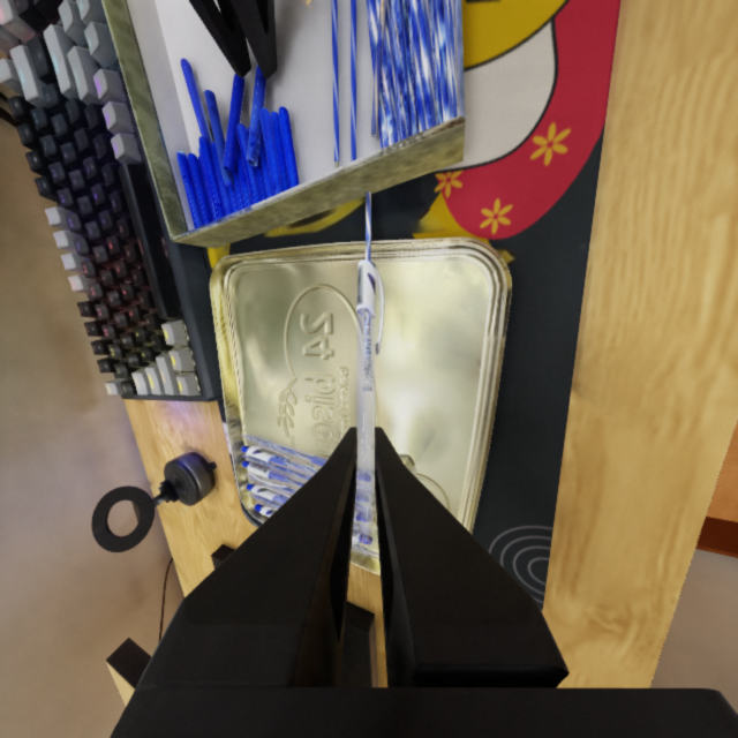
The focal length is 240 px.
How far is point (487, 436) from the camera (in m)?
0.144
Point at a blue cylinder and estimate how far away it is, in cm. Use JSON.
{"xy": [278, 187], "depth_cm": 15.5}
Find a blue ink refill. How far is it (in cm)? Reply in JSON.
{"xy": [354, 69], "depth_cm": 13.1}
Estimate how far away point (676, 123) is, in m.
0.100
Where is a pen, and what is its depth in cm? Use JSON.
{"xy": [364, 334], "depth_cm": 11.5}
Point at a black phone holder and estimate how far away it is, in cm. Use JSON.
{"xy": [195, 484], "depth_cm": 26.7}
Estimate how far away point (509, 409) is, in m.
0.148
